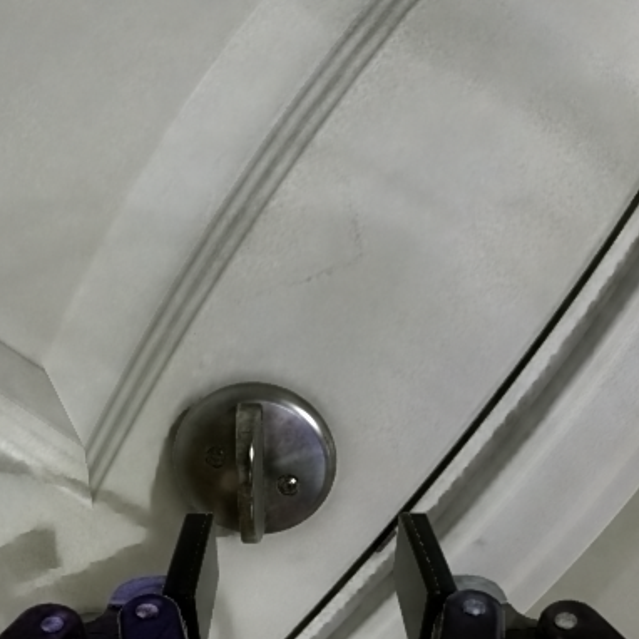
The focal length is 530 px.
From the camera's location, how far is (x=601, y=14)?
0.171m

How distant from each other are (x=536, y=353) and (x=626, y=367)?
1.44 inches

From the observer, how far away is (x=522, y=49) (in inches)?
6.85

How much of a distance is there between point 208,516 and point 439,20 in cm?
18.2

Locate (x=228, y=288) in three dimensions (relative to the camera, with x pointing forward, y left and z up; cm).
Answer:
(18.6, 3.2, 1.1)

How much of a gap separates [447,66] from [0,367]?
0.210 meters

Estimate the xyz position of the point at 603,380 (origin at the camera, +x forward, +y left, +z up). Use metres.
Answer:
(0.181, -0.107, -0.018)

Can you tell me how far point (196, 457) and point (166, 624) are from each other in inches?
4.27

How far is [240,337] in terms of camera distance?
189 millimetres

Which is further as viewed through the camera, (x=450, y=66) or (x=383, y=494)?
(x=383, y=494)

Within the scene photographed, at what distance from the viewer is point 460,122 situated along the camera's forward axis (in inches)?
7.04

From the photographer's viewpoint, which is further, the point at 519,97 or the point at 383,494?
the point at 383,494

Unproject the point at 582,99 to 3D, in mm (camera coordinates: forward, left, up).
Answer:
(177, -99, 89)

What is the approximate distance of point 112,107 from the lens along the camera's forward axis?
0.175m

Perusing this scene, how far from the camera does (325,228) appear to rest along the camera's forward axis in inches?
7.24

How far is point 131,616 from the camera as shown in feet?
0.263

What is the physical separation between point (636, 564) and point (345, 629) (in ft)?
0.478

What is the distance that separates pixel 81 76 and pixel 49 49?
20 millimetres

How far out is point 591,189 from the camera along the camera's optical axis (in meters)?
0.183

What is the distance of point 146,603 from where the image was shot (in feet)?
0.277
